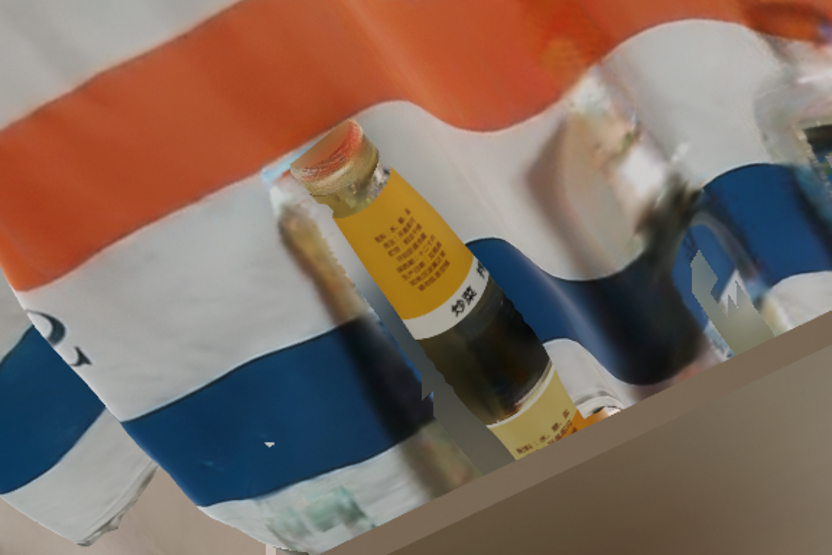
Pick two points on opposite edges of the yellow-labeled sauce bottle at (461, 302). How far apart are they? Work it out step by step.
Physical span ≈ 4.3 cm
Edges: (417, 341), (491, 277)
Span in the image = √((491 - 417)² + (341 - 277)²) = 98 px
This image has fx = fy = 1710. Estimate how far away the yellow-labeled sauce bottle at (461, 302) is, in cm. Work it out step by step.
Depth = focal length × physical span / span in the image = 1710 × 4.3 / 98 = 75.0 cm
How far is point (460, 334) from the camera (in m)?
0.743
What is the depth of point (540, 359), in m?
0.774
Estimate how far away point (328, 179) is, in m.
0.689
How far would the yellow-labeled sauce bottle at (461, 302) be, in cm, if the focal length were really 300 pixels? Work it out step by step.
Depth = focal length × physical span / span in the image = 300 × 4.3 / 98 = 13.2 cm
